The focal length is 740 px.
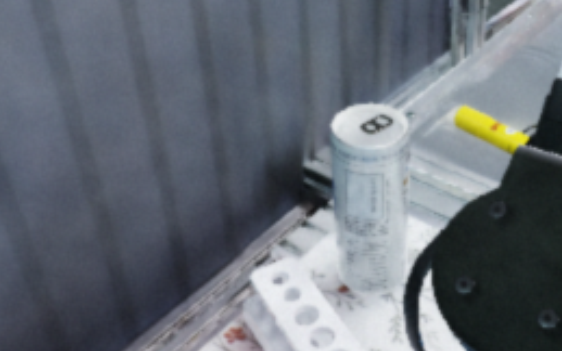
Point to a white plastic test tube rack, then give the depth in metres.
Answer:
[317,341], 0.538 metres

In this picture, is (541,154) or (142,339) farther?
(142,339)

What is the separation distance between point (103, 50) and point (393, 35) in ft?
1.214

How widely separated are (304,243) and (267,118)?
4.62 inches

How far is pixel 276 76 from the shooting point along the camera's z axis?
641 millimetres

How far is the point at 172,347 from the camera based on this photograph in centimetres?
59.7

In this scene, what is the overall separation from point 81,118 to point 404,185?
0.225 metres

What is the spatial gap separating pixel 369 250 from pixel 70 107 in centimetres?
23.1

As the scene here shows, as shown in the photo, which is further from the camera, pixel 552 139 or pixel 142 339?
pixel 142 339

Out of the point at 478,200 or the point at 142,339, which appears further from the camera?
the point at 142,339

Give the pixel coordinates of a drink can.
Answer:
(376, 217)

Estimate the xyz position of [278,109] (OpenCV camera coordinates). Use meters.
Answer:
(-0.001, -0.060, 0.662)

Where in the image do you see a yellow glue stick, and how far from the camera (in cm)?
(489,128), 71.1 cm

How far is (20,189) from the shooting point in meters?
0.490

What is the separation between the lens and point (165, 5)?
515 mm

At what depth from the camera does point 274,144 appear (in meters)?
0.678

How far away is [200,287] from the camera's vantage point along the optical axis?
0.673m

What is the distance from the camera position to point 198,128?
23.29 inches

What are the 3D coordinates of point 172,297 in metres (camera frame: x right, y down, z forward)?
(-0.091, 0.103, 0.657)

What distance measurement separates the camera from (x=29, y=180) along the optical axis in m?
0.492
